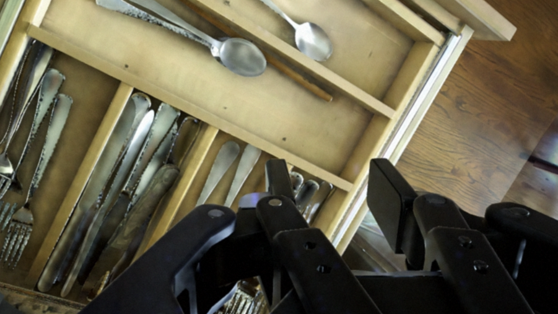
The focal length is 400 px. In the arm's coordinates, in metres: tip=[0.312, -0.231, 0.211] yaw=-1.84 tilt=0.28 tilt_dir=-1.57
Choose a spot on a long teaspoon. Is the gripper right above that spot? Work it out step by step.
Long teaspoon: at (108, 2)
Where the gripper would land: (208, 90)
Error right in the picture ≈ -0.093 m
Error up in the picture ≈ 0.086 m
Picture right, in the arm's axes = (cos(yaw), sin(yaw)) = (cos(-1.84), sin(-1.84)) = (-0.266, -0.964)
Picture up, in the arm's axes = (-sin(yaw), cos(yaw)) = (0.964, -0.266)
Move = error right * picture right + error up * picture up = -0.093 * (-0.266, -0.964) + 0.086 * (0.964, -0.266) = (0.108, 0.067) m
Goal = tip + move = (0.312, -0.231) + (0.108, 0.067) = (0.420, -0.164) m
Distance to move = sqrt(0.108^2 + 0.067^2) = 0.127 m
Lined up (within 0.02 m)? 0.127 >= 0.02, so no
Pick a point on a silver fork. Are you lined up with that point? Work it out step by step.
Silver fork: at (61, 110)
Where the gripper would land: (208, 90)
Error right in the picture ≈ -0.147 m
Error up in the picture ≈ -0.014 m
Picture right, in the arm's axes = (cos(yaw), sin(yaw)) = (cos(-1.84), sin(-1.84)) = (-0.266, -0.964)
Picture up, in the arm's axes = (-sin(yaw), cos(yaw)) = (0.964, -0.266)
Move = error right * picture right + error up * picture up = -0.147 * (-0.266, -0.964) + (-0.014) * (0.964, -0.266) = (0.026, 0.145) m
Goal = tip + move = (0.312, -0.231) + (0.026, 0.145) = (0.338, -0.086) m
Distance to move = sqrt(0.026^2 + 0.145^2) = 0.147 m
Lined up (within 0.02 m)? 0.147 >= 0.02, so no
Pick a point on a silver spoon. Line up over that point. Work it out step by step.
Silver spoon: at (236, 54)
Where the gripper would land: (208, 90)
Error right in the picture ≈ 0.027 m
Error up in the picture ≈ 0.037 m
Picture right, in the arm's axes = (cos(yaw), sin(yaw)) = (cos(-1.84), sin(-1.84)) = (-0.266, -0.964)
Picture up, in the arm's axes = (-sin(yaw), cos(yaw)) = (0.964, -0.266)
Move = error right * picture right + error up * picture up = 0.027 * (-0.266, -0.964) + 0.037 * (0.964, -0.266) = (0.028, -0.036) m
Goal = tip + move = (0.312, -0.231) + (0.028, -0.036) = (0.340, -0.267) m
Distance to move = sqrt(0.028^2 + (-0.036)^2) = 0.046 m
Lined up before the move (within 0.02 m)? 0.046 >= 0.02, so no
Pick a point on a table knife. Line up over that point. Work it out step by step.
Table knife: at (93, 190)
Where the gripper would land: (208, 90)
Error right in the picture ≈ -0.125 m
Error up in the picture ≈ -0.097 m
Picture right, in the arm's axes = (cos(yaw), sin(yaw)) = (cos(-1.84), sin(-1.84)) = (-0.266, -0.964)
Picture up, in the arm's axes = (-sin(yaw), cos(yaw)) = (0.964, -0.266)
Move = error right * picture right + error up * picture up = -0.125 * (-0.266, -0.964) + (-0.097) * (0.964, -0.266) = (-0.060, 0.146) m
Goal = tip + move = (0.312, -0.231) + (-0.060, 0.146) = (0.252, -0.085) m
Distance to move = sqrt((-0.060)^2 + 0.146^2) = 0.158 m
Lined up before the move (within 0.02 m)? 0.158 >= 0.02, so no
